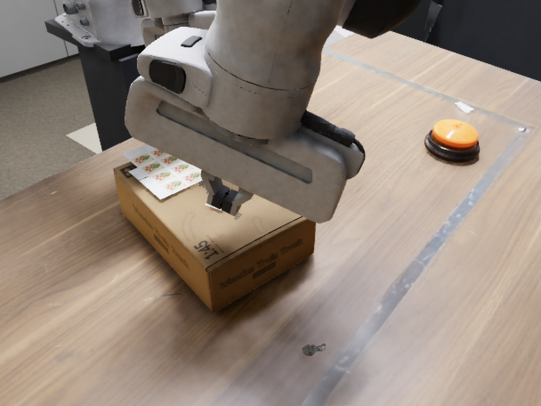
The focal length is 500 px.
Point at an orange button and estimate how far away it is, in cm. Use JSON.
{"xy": [463, 146], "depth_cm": 76.8}
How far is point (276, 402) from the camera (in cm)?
45.5
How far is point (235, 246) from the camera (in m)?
0.502
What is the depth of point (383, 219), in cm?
66.4
